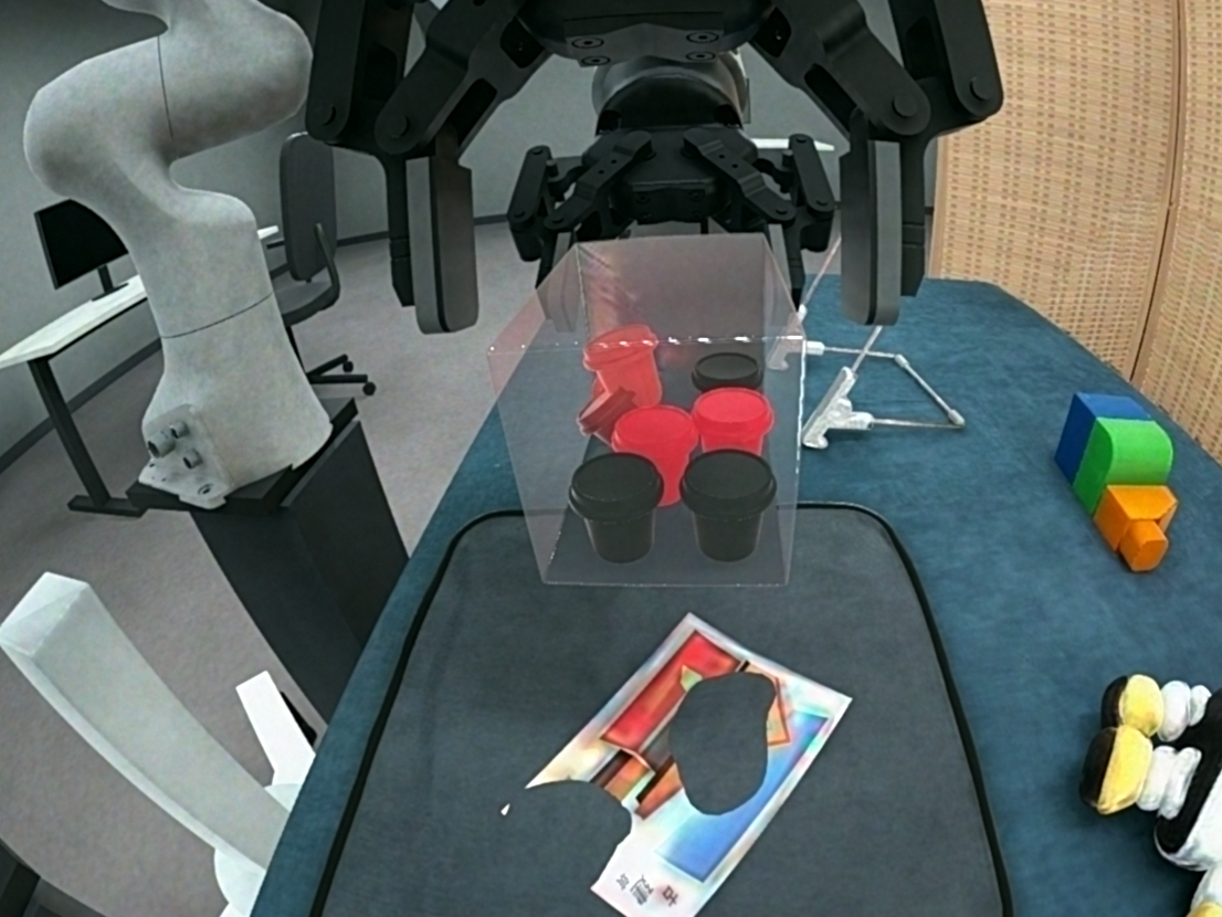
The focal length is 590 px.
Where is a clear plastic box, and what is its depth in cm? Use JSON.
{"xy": [698, 376], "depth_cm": 13.4}
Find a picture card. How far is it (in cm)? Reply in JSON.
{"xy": [662, 878], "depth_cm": 18.7}
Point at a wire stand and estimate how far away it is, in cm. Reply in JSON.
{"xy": [829, 410], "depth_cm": 42.4}
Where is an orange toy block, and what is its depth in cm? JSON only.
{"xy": [1130, 530], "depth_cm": 28.6}
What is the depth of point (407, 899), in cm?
17.9
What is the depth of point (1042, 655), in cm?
25.2
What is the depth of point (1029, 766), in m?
0.203
